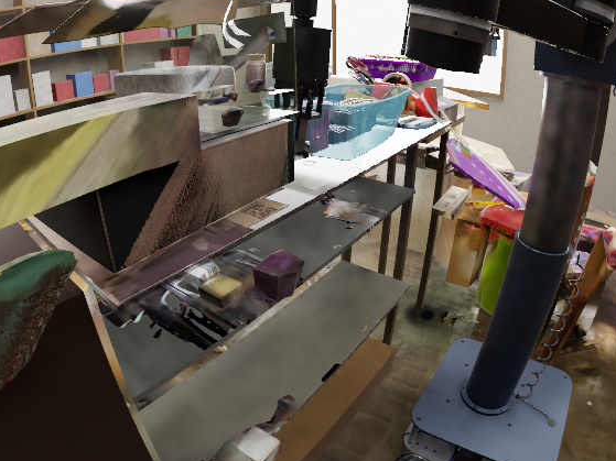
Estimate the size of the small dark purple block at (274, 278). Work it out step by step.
True size ≈ 9.8 cm
Edges: (267, 296), (286, 250)
Size in the image = √((286 - 267)² + (296 - 250)²) = 50 px
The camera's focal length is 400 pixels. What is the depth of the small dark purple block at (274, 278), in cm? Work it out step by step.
Depth = focal length × true size / size in the image = 400 × 9.8 / 50 = 78.4 cm
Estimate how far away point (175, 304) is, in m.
0.743
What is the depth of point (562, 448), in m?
1.034
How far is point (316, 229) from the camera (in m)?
1.018
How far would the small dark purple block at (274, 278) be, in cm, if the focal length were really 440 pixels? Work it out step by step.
Depth = focal length × true size / size in the image = 440 × 9.8 / 50 = 86.2 cm
